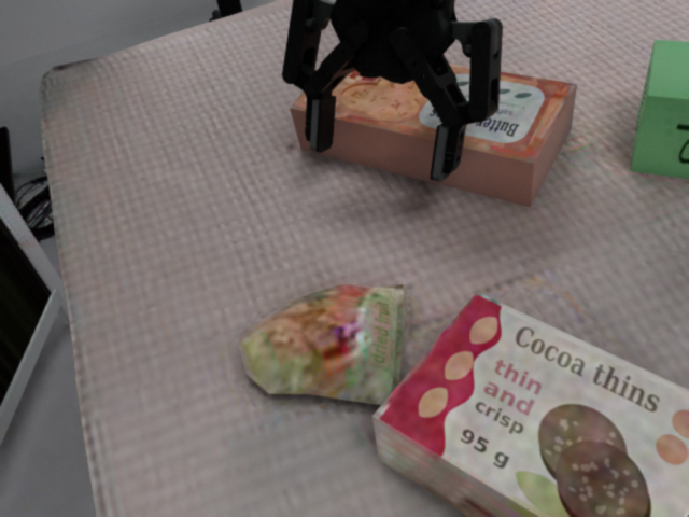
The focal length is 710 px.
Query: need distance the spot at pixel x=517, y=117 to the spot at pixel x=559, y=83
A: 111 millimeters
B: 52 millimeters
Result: B: 52 millimeters
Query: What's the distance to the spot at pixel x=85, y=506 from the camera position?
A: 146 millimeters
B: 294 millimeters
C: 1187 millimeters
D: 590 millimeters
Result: C: 1187 millimeters
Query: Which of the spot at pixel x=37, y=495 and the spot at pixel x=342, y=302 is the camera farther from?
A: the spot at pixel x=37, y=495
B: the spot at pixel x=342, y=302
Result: A: the spot at pixel x=37, y=495
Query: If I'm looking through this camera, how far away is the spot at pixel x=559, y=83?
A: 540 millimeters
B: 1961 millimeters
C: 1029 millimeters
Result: A: 540 millimeters
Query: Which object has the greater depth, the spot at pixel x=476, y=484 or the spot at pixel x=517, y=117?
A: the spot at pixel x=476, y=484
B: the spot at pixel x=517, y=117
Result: B: the spot at pixel x=517, y=117
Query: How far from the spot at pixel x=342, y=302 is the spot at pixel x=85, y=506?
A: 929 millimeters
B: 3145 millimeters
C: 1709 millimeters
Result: A: 929 millimeters
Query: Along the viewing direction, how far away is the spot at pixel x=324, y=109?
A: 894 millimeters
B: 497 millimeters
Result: B: 497 millimeters
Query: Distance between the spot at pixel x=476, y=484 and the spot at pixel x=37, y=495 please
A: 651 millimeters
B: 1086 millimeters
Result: B: 1086 millimeters
